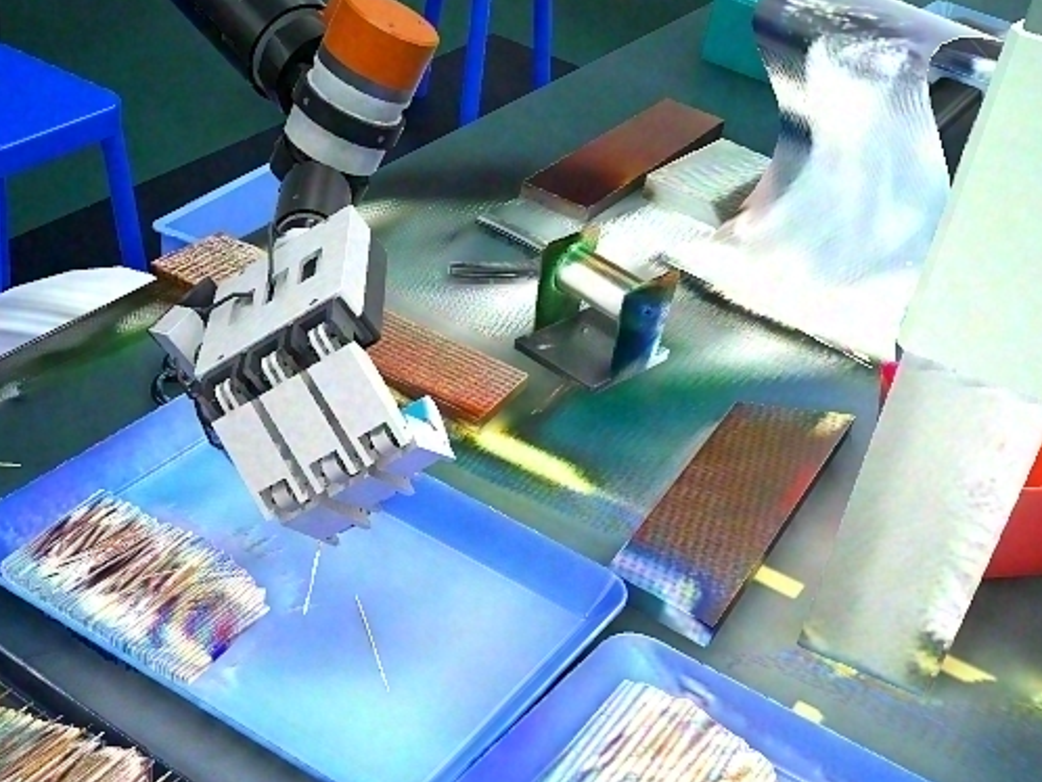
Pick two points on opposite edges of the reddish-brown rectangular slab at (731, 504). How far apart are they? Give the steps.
Physical span ≈ 9.0 cm
Opposite edges: (682, 471), (780, 537)
Apparent span = √((780 - 682)² + (537 - 471)²) = 118 px
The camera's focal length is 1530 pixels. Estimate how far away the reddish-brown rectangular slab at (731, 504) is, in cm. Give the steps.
Distance = focal length · physical span / apparent span = 1530 · 9.0 / 118 = 116.7 cm
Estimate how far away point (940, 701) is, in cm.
101.4
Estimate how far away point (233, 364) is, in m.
0.829
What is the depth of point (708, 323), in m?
1.370
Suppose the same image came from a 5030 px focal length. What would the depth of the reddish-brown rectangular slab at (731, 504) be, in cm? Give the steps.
Distance = focal length · physical span / apparent span = 5030 · 9.0 / 118 = 383.6 cm
